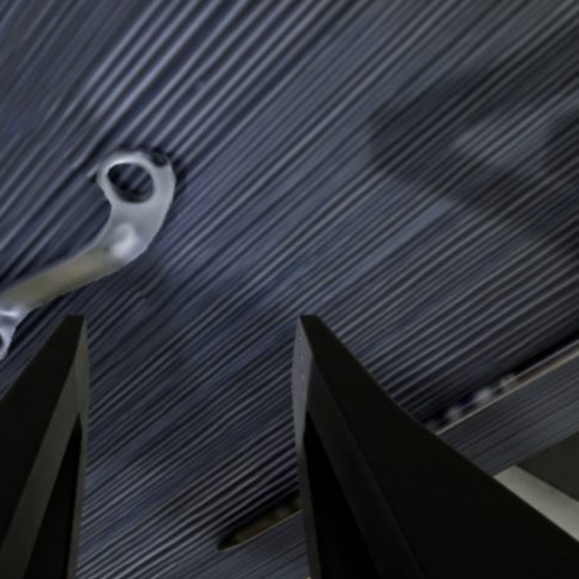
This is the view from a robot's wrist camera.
how much distance between gripper fingers and the point at x=122, y=221
Answer in cm.
=> 6.1 centimeters
Is the closest approach of the TCP's axis to the point at x=354, y=133 within 1.8 centimeters?
=> nope
In the approach direction, what's the distance between the fingertips and the point at x=354, y=133, in cm?
=> 5.6 centimeters
